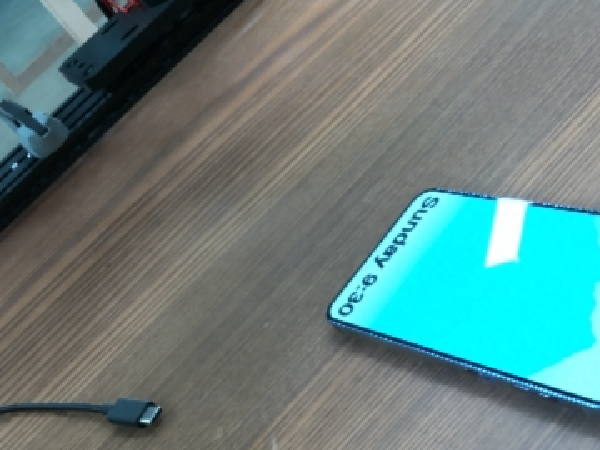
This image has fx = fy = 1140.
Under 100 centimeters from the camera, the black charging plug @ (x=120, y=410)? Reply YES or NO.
YES
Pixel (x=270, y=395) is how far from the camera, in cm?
43.5 centimeters
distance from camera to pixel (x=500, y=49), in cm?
51.6 centimeters
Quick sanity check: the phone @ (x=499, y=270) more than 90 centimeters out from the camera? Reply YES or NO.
NO
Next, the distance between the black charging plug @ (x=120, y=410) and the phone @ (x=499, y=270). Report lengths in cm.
17.8 centimeters
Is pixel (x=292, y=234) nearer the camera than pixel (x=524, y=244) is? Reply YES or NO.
NO
